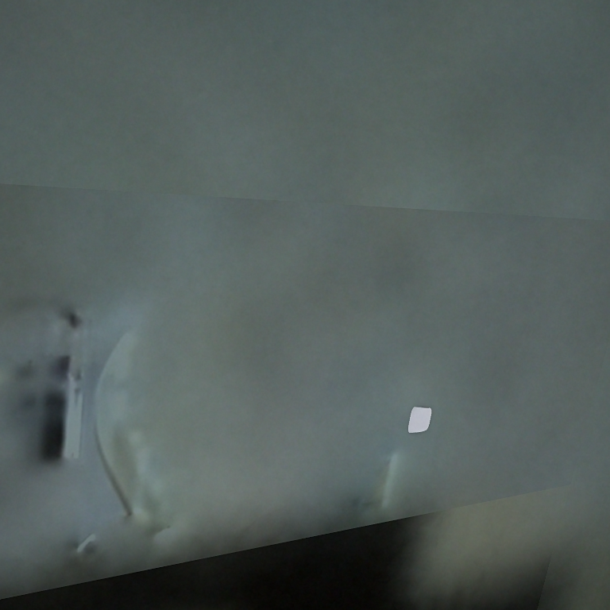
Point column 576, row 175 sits 122 centimeters from the camera.
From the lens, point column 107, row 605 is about 103 centimeters away.
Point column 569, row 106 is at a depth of 117 centimeters.
